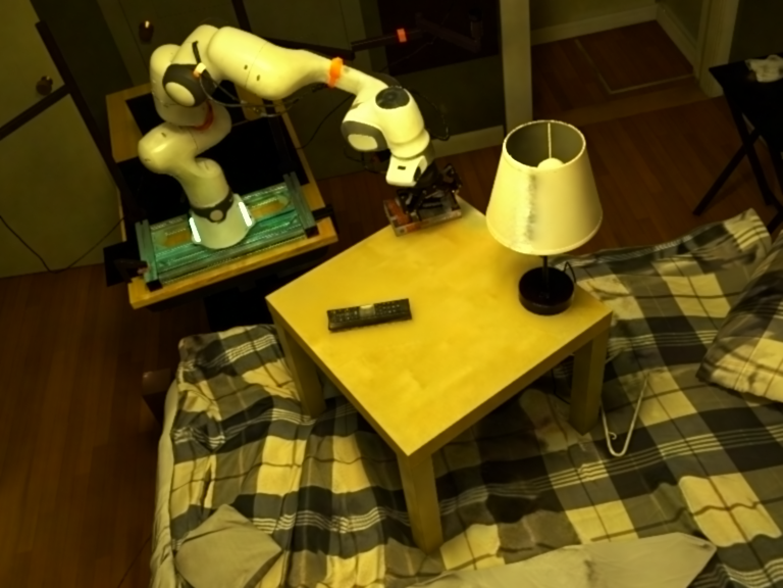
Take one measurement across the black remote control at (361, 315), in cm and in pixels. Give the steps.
Real size ≈ 17.9 cm
Endpoints: (328, 320), (409, 309)
Apparent size = √((409 - 328)² + (320 - 309)²) = 82 px
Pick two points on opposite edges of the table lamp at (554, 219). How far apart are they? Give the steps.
Real size ≈ 21.0 cm
Endpoints: (489, 203), (597, 230)
Apparent size = √((597 - 489)² + (230 - 203)²) = 111 px
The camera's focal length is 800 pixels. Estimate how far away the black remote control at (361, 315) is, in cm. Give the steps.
Depth = focal length · real size / apparent size = 800 · 17.9 / 82 = 174.6 cm
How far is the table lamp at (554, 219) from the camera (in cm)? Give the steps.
Depth = focal length · real size / apparent size = 800 · 21.0 / 111 = 151.4 cm
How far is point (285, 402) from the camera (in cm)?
215.1
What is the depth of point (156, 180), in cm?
260.5
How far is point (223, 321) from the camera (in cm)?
316.9
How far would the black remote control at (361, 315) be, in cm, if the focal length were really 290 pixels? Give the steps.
Depth = focal length · real size / apparent size = 290 · 17.9 / 82 = 63.3 cm
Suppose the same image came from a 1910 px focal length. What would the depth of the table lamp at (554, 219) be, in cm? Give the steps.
Depth = focal length · real size / apparent size = 1910 · 21.0 / 111 = 361.4 cm
